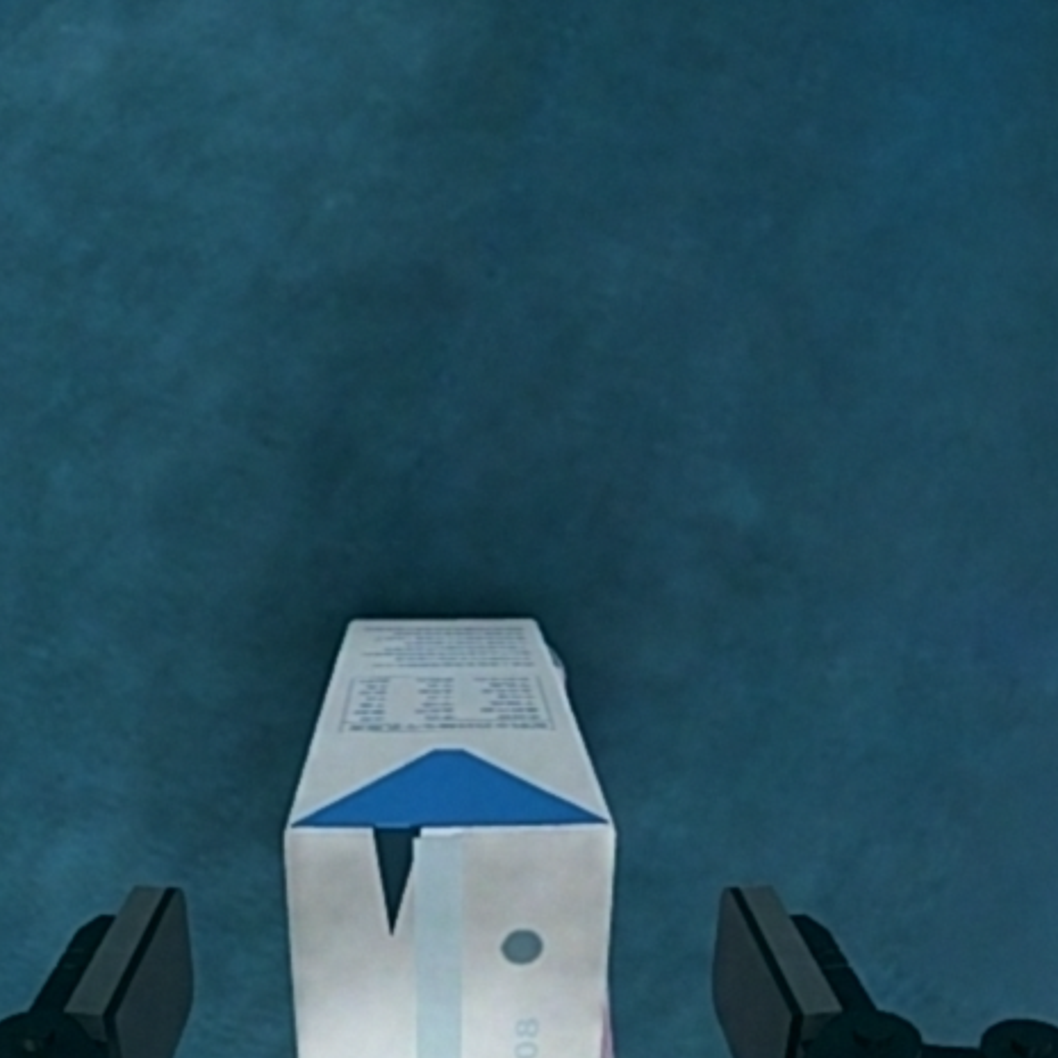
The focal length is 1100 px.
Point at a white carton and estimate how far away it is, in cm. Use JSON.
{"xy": [401, 999], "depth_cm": 13.0}
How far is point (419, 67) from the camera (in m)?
0.22
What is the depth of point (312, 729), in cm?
23.6
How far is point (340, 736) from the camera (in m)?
0.16
